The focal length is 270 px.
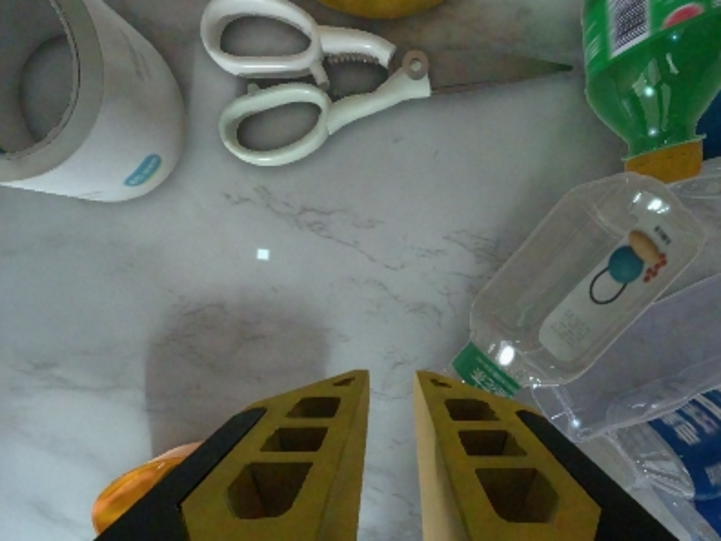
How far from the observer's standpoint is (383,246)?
0.177 meters

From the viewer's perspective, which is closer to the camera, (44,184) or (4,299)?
(44,184)

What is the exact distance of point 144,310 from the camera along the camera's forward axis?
19.5cm

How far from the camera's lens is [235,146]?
169 millimetres

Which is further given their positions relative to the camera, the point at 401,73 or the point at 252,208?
the point at 252,208

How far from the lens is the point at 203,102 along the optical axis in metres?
0.181

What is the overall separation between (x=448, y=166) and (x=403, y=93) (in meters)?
0.047

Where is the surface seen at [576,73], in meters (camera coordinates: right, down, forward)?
(0.136, -0.120, 0.158)

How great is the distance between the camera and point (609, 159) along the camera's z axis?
0.159 m

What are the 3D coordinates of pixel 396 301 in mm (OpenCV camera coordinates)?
(28, 23, 179)

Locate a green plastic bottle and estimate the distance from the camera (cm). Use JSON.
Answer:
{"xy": [665, 4], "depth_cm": 10.6}

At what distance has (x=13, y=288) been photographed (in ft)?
0.660

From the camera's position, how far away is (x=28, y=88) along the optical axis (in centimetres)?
19.0

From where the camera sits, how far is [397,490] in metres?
0.190

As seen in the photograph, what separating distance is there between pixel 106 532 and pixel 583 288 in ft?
0.520

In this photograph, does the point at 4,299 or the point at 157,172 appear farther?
the point at 4,299

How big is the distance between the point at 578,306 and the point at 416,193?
111 millimetres

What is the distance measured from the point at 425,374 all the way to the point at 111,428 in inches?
9.41

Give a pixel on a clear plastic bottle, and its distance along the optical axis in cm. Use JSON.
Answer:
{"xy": [525, 305], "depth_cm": 11.8}

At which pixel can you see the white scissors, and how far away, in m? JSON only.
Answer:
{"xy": [417, 79], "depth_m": 0.157}
